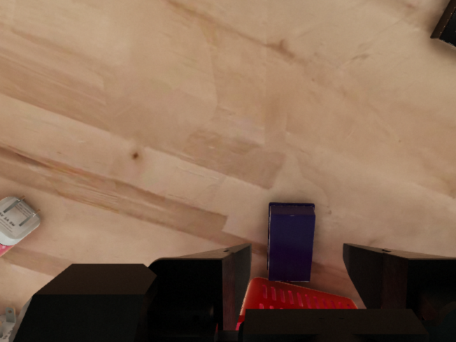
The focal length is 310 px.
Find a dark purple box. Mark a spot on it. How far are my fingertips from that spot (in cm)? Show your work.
Where the fingertips would meet: at (297, 247), depth ≈ 18.7 cm
Dark purple box: at (291, 235), depth ≈ 20.9 cm
Ahead = object depth - fingertip depth = 20.9 - 18.7 = 2.2 cm
Right of the fingertips ≈ -0.1 cm
Down from the fingertips ≈ 0.0 cm
Total distance = √(ahead² + right² + down²) = √(2.2² + (-0.1)² + 0.0²) = 2.2 cm
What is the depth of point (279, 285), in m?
0.23
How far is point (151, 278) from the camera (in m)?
0.10
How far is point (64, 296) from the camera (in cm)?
9.2
